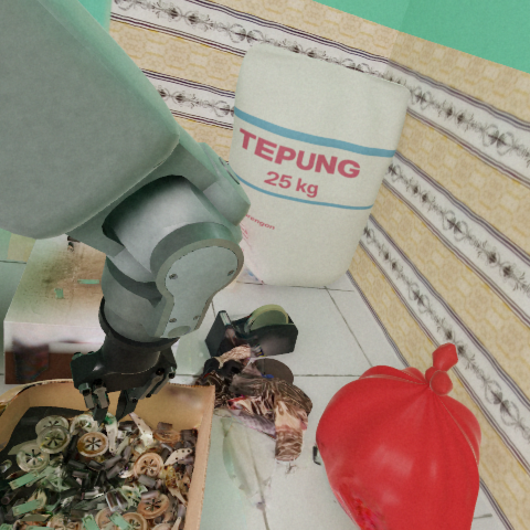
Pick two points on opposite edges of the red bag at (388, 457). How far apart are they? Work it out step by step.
True size ≈ 23.3 cm
Endpoints: (327, 476), (480, 429)
Size in pixels = √((480 - 327)² + (476 - 429)²) = 160 px
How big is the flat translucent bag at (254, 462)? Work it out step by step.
True size ≈ 8.0 cm
Endpoints: (222, 452), (273, 469)
Size in pixels = √((273 - 222)² + (469 - 452)²) = 54 px
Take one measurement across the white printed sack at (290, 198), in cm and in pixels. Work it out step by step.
True size ≈ 50.4 cm
Endpoints: (266, 283), (331, 63)
Size in pixels = √((331 - 266)² + (283 - 63)²) = 229 px
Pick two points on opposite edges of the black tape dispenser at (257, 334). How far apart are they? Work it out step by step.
True size ≈ 16.8 cm
Endpoints: (208, 333), (296, 335)
Size in pixels = √((296 - 208)² + (335 - 333)²) = 88 px
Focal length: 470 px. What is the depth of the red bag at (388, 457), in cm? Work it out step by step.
Distance = focal length × true size / size in pixels = 470 × 23.3 / 160 = 68.4 cm
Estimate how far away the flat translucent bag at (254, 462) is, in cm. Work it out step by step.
Distance = focal length × true size / size in pixels = 470 × 8.0 / 54 = 69.6 cm
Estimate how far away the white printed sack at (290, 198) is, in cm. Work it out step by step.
Distance = focal length × true size / size in pixels = 470 × 50.4 / 229 = 103.4 cm
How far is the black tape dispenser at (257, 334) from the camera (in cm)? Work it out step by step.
Distance = focal length × true size / size in pixels = 470 × 16.8 / 88 = 89.7 cm
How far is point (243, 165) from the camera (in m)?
1.00
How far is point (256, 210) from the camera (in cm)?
102.2
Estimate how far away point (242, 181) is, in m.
1.02
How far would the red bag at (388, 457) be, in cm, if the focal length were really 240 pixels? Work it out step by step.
Distance = focal length × true size / size in pixels = 240 × 23.3 / 160 = 35.0 cm
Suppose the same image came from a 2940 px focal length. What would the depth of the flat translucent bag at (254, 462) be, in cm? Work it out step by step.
Distance = focal length × true size / size in pixels = 2940 × 8.0 / 54 = 435.6 cm
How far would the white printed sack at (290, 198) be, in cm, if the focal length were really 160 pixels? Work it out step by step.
Distance = focal length × true size / size in pixels = 160 × 50.4 / 229 = 35.2 cm
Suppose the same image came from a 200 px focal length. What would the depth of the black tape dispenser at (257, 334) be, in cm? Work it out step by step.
Distance = focal length × true size / size in pixels = 200 × 16.8 / 88 = 38.2 cm
